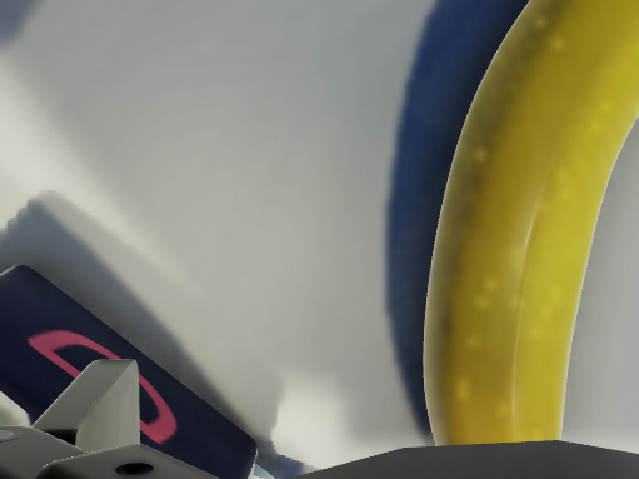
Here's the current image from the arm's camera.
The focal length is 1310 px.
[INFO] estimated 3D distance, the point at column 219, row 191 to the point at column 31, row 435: 190 mm
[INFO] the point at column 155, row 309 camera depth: 339 mm
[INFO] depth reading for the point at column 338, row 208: 332 mm
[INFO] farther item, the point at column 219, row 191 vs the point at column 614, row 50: the point at column 219, row 191
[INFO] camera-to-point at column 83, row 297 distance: 339 mm
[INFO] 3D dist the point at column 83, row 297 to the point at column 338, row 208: 69 mm
